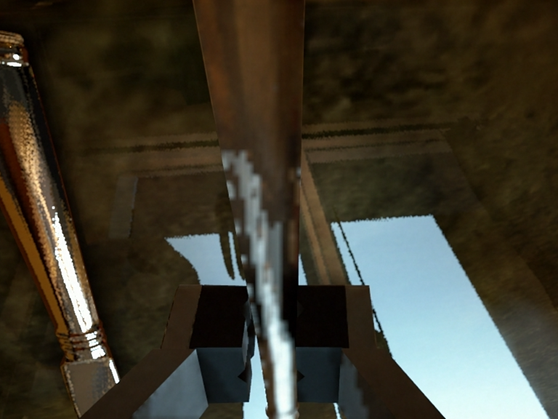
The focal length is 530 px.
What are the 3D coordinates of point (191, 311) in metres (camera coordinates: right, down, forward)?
(-0.016, 0.019, 0.102)

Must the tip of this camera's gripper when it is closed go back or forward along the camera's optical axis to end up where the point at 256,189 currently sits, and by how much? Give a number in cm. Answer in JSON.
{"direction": "back", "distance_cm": 2.2}

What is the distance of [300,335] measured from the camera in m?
0.10

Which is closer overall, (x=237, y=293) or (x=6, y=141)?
(x=237, y=293)

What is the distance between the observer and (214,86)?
8.4 cm

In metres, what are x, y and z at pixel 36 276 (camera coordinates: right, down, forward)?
(-0.073, 0.020, 0.166)

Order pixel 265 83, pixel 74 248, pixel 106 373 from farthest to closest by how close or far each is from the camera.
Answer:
1. pixel 106 373
2. pixel 74 248
3. pixel 265 83

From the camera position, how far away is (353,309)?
10.0 cm

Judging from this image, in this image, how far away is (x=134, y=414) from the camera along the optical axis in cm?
8.5

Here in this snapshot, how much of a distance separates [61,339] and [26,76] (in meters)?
0.09

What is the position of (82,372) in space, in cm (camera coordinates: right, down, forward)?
(-7.1, 5.9, 19.7)

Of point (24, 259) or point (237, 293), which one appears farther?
point (24, 259)

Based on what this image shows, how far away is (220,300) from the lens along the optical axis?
104 millimetres

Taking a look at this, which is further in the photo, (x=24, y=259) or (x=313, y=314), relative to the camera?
(x=24, y=259)

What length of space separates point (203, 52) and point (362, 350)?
0.06 metres

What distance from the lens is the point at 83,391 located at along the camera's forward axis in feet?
0.67

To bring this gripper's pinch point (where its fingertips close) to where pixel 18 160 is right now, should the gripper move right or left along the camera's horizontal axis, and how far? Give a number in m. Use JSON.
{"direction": "left", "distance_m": 0.065}

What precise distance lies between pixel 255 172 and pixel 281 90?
14 mm

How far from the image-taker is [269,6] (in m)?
0.08

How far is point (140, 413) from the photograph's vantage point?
0.09 m

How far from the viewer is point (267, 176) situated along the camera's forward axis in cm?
9.2

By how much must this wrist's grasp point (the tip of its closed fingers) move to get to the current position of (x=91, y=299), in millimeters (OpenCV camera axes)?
(-60, 10, 62)

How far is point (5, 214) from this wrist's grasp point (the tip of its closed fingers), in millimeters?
85

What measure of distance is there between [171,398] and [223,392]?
0.01 meters

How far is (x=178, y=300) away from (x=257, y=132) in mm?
38

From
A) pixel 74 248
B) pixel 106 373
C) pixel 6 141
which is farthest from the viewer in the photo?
pixel 106 373

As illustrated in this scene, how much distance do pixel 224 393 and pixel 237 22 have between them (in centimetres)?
6.8
